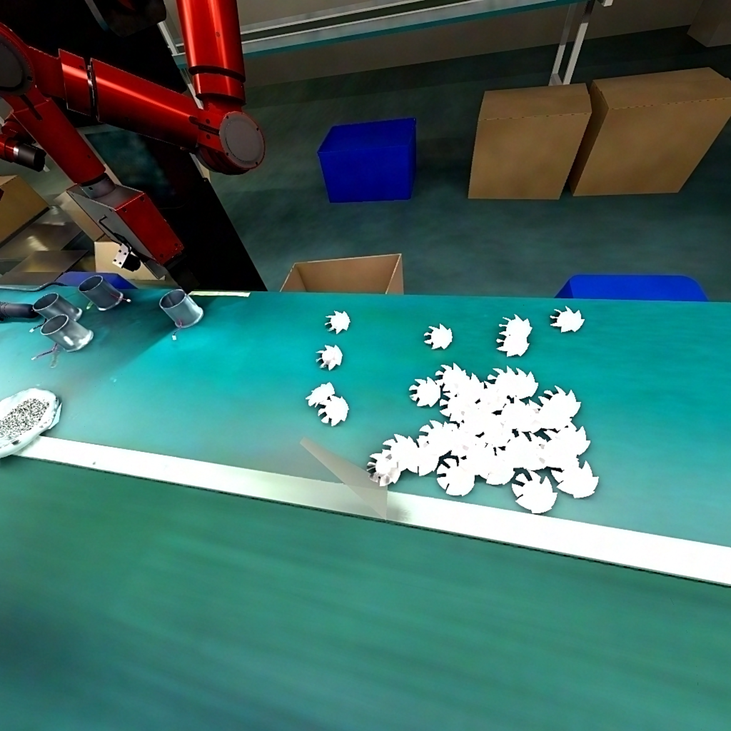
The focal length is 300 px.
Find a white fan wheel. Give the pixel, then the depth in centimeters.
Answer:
(525,457), 35.9 centimeters

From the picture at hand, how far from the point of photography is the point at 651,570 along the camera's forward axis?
305 millimetres

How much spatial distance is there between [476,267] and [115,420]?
1.644 metres

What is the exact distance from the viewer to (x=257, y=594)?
1.140ft

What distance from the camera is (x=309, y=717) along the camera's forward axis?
0.287 meters

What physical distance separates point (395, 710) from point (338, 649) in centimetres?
6.9

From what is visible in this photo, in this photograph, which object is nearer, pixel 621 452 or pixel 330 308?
pixel 621 452

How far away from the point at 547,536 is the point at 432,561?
0.127 meters

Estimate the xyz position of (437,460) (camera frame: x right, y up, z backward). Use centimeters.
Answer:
(9.2, -12.0, -38.6)

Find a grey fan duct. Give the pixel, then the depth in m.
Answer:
(182, 302), 0.575 m

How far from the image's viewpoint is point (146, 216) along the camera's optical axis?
0.404 metres

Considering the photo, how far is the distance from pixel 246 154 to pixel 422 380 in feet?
1.554

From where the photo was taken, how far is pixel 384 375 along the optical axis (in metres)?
0.481

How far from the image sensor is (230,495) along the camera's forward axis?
414 mm

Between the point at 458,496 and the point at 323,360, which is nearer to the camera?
the point at 458,496

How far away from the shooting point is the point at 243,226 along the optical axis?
223.0 centimetres

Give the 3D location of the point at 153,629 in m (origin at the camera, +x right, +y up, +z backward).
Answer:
(-0.240, -0.299, -0.343)

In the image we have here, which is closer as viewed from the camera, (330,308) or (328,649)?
(328,649)

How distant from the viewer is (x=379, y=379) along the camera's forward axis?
0.478m
